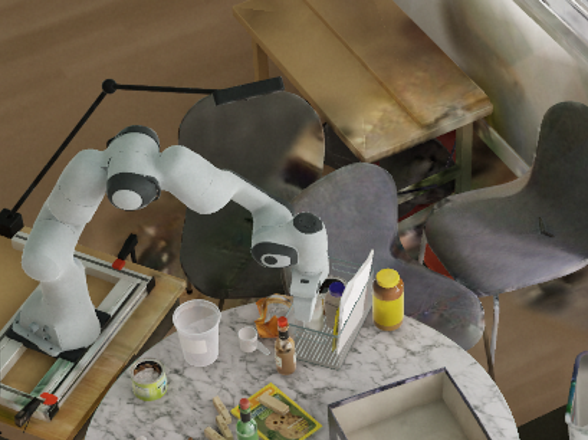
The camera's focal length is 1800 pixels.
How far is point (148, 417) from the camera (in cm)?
433.1
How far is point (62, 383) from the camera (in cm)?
439.9
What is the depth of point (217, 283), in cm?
502.2
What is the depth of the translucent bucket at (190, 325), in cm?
447.3
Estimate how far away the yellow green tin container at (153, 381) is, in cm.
447.9
